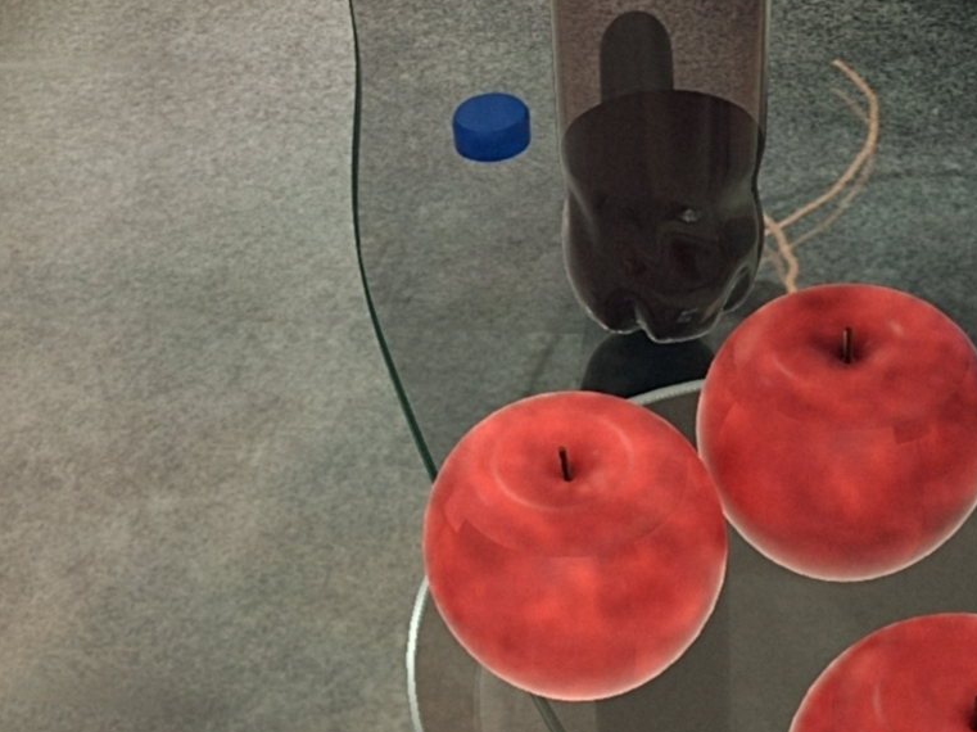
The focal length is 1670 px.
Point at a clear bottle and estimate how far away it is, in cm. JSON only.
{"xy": [637, 13], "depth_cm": 45.5}
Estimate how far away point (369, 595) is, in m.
1.005
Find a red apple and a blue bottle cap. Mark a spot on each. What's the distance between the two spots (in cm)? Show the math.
Red apple: pixel (892, 466), depth ≈ 40.5 cm
Blue bottle cap: pixel (502, 135), depth ≈ 62.6 cm
Difference in the image plane ≈ 14.2 cm
Depth difference = 62.6 - 40.5 = 22.1 cm
Straight-line distance = sqrt(difference in the image plane^2 + depth difference^2) = sqrt(14.2^2 + 22.1^2) = 26.3 cm
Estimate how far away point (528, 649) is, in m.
0.400
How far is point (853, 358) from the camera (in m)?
0.428
